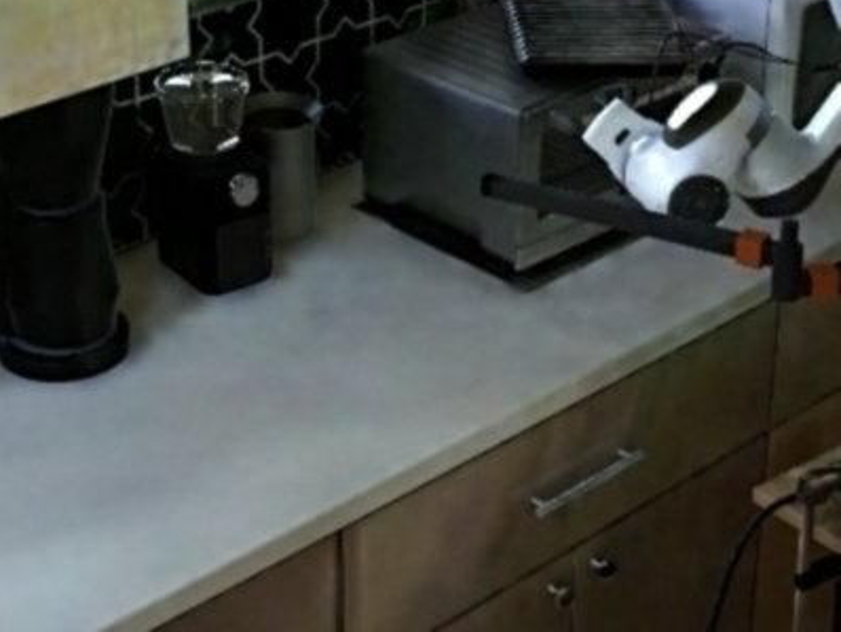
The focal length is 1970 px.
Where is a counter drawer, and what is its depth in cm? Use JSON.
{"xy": [510, 499], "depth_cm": 238.4}
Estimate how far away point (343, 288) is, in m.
2.621
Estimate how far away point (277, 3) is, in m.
2.786
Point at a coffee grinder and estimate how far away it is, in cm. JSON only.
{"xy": [197, 227], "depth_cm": 256.9}
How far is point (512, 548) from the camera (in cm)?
241.7
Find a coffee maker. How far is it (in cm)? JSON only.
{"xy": [66, 275], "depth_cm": 237.0}
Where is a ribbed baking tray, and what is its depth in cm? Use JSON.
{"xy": [573, 41], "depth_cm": 265.8}
